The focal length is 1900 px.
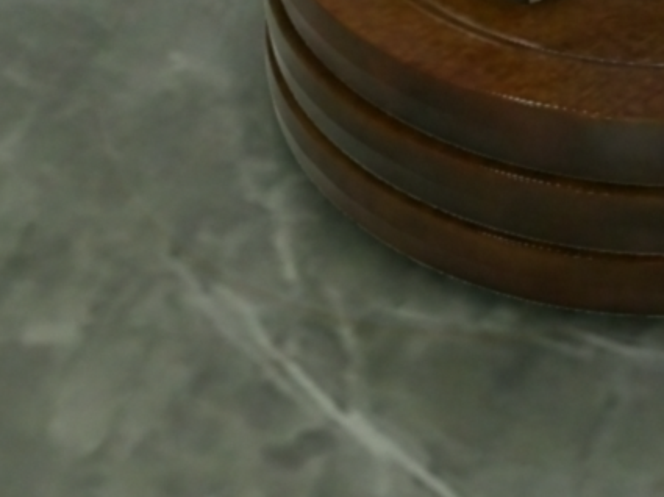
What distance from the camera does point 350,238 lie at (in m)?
0.274

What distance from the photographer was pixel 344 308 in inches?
10.38

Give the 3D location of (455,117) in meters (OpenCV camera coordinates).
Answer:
(0.016, -0.017, 0.247)

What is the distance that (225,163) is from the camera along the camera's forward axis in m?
0.287

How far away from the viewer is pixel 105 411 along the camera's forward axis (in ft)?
0.825

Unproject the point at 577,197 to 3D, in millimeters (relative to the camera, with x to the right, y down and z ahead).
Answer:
(31, -7, 246)

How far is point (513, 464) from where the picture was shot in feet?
0.797

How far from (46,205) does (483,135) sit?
7.2 cm

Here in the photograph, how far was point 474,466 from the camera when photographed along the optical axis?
243mm

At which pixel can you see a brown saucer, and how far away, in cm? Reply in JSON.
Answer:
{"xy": [458, 244], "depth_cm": 25.9}

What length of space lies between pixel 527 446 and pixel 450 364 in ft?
0.055

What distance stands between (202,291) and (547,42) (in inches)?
2.31

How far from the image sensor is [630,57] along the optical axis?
25.0 centimetres

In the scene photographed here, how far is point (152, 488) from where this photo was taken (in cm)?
24.2
